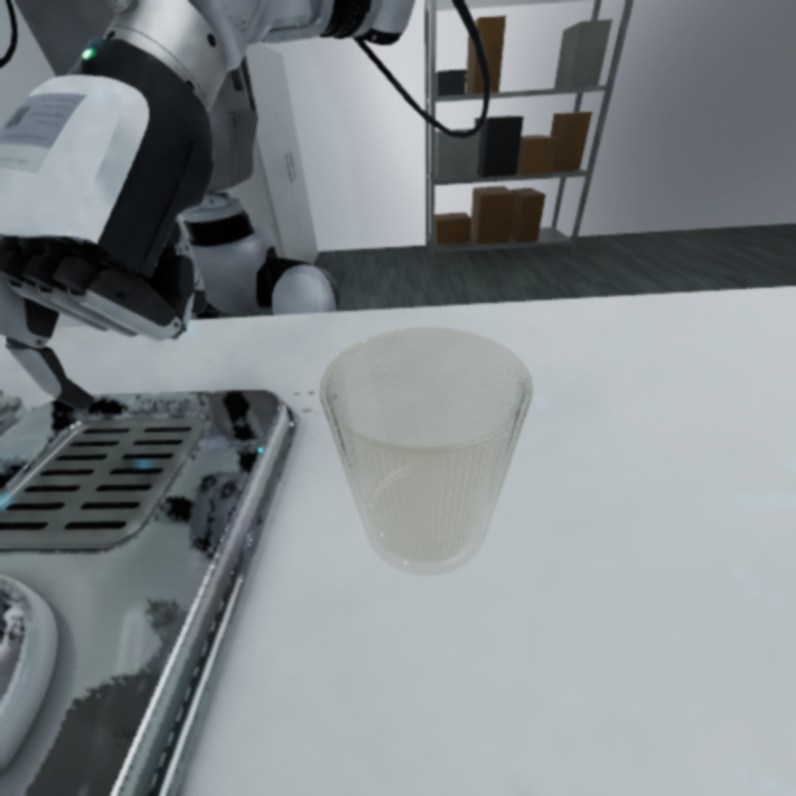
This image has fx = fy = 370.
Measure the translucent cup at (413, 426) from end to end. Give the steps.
Actual size: about 11.9 cm
Endpoints: (373, 550), (446, 328)
Size in the image = sqrt((446 - 373)^2 + (550 - 328)^2) = 234 px
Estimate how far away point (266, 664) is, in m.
0.163
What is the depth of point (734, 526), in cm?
20.3
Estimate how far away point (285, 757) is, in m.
0.139
